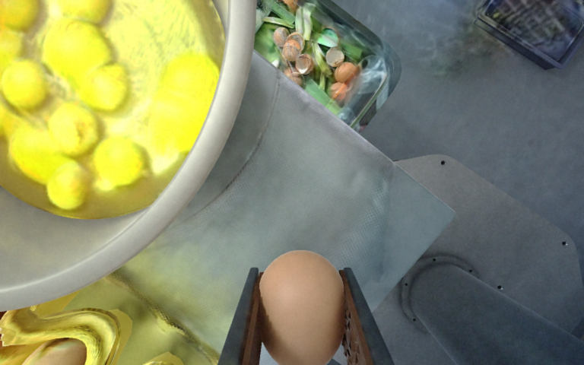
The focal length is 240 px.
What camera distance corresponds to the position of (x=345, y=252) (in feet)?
0.59

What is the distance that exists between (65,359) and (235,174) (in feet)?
0.46

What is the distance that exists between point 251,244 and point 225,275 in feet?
0.10

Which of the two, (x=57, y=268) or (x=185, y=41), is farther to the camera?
(x=185, y=41)

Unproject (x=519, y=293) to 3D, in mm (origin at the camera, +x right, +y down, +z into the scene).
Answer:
(550, 269, 587)

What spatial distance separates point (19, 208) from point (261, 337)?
0.19 meters

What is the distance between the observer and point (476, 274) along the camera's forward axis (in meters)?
0.58

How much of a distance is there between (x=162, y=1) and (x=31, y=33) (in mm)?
92

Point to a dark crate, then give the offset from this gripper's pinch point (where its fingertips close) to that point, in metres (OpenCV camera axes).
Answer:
(529, 53), offset (0.860, -0.522, 0.766)

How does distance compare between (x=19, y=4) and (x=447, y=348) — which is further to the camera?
(x=447, y=348)

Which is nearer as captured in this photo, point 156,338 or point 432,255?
point 156,338

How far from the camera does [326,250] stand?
0.18m

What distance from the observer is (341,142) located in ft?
0.58

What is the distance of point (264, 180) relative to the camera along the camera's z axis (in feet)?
0.60

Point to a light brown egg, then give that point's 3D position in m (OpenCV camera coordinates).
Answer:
(299, 325), at (0.003, 0.053, 0.090)

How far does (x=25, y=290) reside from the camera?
3.96 inches

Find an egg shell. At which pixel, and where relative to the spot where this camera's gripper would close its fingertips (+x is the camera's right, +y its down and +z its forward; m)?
(290, 51), offset (-0.007, -0.333, 0.400)

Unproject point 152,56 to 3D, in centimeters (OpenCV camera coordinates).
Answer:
(-9.2, -8.3, 16.1)

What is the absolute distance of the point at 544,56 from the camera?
0.85 metres

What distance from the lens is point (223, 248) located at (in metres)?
0.18
